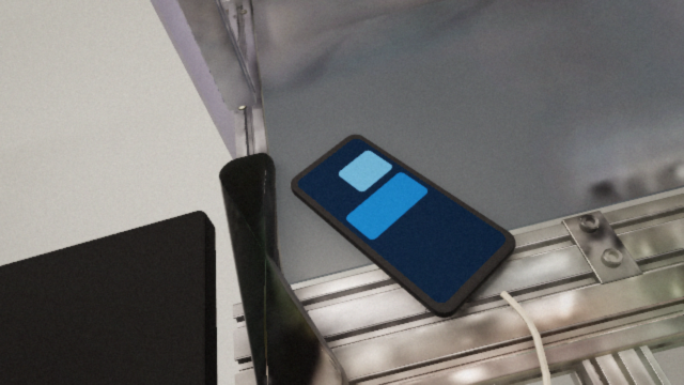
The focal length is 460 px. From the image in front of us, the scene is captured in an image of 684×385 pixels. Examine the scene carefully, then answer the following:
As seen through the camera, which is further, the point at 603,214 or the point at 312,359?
the point at 603,214

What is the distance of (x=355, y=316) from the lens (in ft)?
0.997

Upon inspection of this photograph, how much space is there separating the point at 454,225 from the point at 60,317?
0.303m

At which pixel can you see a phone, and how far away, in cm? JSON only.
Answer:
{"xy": [404, 236], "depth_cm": 31.9}

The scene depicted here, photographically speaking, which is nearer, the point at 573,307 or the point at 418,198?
the point at 573,307

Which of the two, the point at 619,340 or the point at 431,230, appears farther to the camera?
the point at 431,230

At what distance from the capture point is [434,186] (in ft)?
1.125

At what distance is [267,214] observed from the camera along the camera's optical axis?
345 mm

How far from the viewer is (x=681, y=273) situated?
11.28 inches

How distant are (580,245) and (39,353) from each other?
390 millimetres

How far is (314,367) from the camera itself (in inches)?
10.24

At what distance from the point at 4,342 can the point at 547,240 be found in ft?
1.324

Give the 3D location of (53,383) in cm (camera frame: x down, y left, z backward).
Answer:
(13.2, 19.9, -31.5)

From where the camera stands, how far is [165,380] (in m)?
0.304

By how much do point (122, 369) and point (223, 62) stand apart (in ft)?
0.859

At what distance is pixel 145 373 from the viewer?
0.309 meters

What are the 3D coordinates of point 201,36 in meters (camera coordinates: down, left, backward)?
(-0.133, 0.120, -0.390)

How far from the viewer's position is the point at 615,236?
1.010 feet
